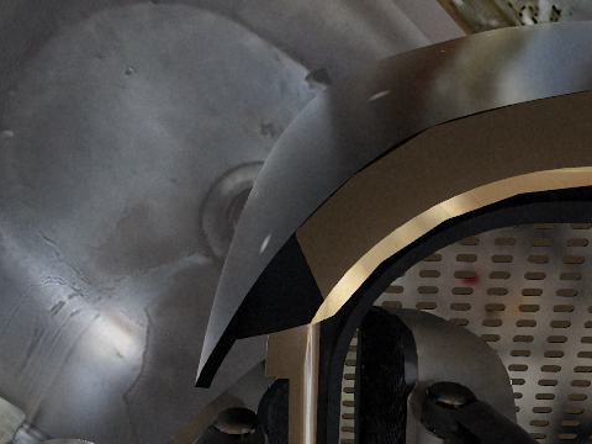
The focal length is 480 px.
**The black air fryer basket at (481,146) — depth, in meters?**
0.082 meters

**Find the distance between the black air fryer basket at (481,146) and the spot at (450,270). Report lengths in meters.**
0.130 meters

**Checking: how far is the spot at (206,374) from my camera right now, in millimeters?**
97 millimeters

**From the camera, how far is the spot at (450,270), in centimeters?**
20.3 centimeters

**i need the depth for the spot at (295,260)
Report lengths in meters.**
0.089 meters

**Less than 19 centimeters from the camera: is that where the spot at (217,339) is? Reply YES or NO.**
YES

